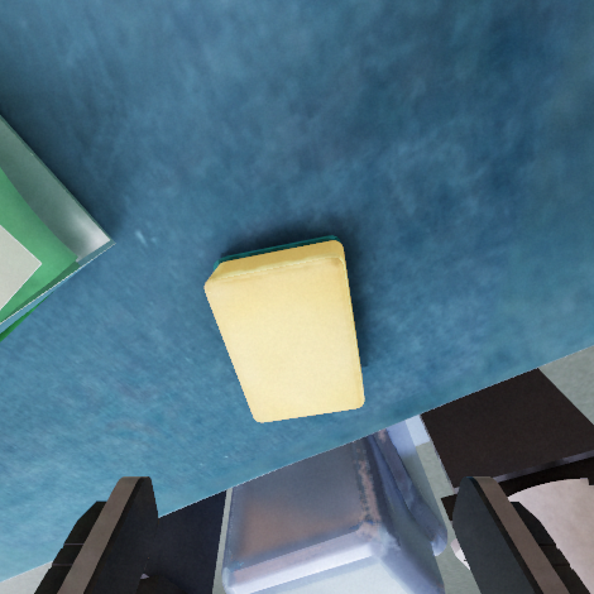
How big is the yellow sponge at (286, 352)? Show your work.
Physical size ≈ 10.9 cm
Edges: (270, 247), (296, 417)
Size in pixels = √((296 − 270)² + (417 − 247)²) = 172 px
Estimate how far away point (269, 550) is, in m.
0.359
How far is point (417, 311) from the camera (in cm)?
22.0
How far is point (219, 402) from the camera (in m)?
0.256
